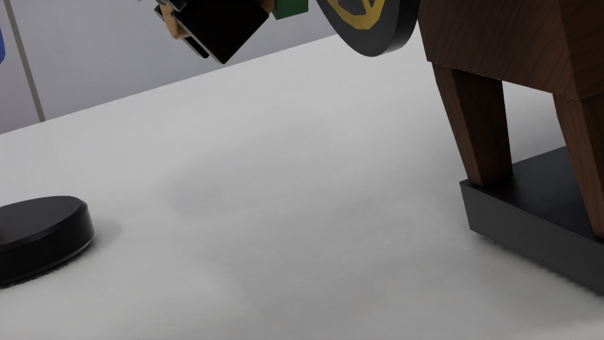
From the camera, how far is the surface at (457, 288)? Use a full sentence.
The picture puts the surface at (457, 288) at a depth of 44.7 cm.

Find out if the surface at (166, 42) is farther than 190 cm from the camera
no

Range to the surface at (461, 153)? Use a full sentence.
The estimated depth of the surface at (461, 153) from the camera is 48.0 cm.

